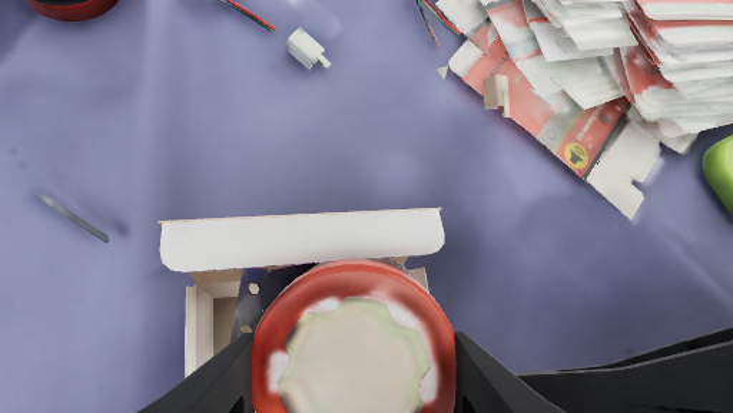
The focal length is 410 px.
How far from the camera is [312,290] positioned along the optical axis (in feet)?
0.324

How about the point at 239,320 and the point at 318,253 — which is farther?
the point at 239,320

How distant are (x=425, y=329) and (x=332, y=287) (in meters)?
0.024

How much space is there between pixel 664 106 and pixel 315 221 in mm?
236

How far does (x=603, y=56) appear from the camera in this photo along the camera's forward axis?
254 mm

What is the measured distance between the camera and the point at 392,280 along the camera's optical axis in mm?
99

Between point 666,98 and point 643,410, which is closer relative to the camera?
point 643,410

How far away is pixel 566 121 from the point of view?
0.248 m

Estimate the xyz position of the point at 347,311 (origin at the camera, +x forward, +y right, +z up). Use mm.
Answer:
(99, -5, -25)

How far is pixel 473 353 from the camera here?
3.48 inches

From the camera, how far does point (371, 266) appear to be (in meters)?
0.101

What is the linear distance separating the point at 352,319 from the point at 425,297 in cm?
1.8

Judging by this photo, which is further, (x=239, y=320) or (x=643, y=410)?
(x=239, y=320)

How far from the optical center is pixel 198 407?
0.226 ft

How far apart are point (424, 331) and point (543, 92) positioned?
0.201 m

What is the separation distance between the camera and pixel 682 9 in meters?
0.235

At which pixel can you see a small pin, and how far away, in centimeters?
(90, 230), 19.1 centimeters

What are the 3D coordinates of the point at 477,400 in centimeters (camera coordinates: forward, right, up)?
(8.2, 2.2, -3.8)
